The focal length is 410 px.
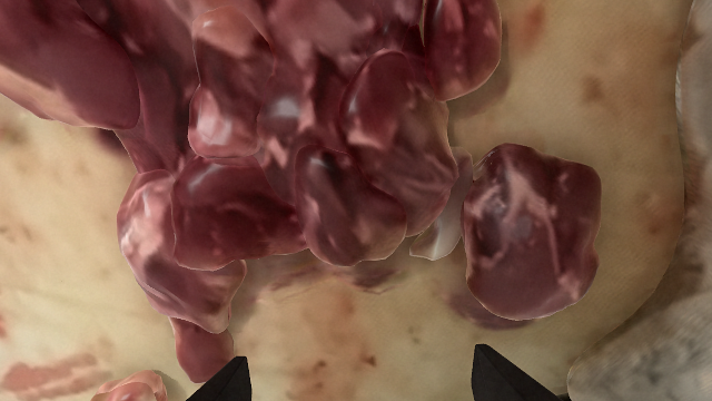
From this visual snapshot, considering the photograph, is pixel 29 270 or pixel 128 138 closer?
pixel 128 138

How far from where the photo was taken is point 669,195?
0.597 feet

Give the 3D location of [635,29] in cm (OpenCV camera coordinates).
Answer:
(10.7, -6.6, 15.8)

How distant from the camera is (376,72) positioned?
0.444 ft

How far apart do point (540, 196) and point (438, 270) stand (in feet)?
0.195

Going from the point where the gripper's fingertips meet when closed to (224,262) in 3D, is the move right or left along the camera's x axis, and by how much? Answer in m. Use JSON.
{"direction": "left", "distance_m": 0.049}

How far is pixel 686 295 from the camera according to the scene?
18.2 cm

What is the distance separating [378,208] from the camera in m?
0.148

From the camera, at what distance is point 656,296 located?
197mm

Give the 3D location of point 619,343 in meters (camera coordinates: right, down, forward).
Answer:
(0.126, 0.068, 0.196)

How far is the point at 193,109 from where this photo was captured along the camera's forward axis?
0.138 m

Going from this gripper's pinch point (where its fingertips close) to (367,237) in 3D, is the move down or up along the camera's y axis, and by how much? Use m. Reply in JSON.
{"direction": "up", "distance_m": 0.031}

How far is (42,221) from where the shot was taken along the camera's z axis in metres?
0.183

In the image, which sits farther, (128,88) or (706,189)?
(706,189)

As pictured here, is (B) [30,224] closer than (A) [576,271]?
No

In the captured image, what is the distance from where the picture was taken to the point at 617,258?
19.3 centimetres

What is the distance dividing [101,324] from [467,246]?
180 mm

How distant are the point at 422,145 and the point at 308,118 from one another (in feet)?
0.134

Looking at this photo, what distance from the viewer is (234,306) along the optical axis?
20.0 centimetres

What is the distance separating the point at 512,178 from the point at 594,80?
0.170 feet

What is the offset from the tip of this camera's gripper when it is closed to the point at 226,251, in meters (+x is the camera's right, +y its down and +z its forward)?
(-0.048, -0.026, 0.039)

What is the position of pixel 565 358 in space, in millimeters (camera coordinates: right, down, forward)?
(109, 82, 213)

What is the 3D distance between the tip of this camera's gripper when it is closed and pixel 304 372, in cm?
11.8

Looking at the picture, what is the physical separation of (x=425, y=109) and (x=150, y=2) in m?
0.094

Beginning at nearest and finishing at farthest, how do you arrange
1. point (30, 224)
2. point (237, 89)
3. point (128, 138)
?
point (237, 89), point (128, 138), point (30, 224)

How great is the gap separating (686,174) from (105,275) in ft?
0.857

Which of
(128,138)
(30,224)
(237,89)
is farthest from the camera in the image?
(30,224)
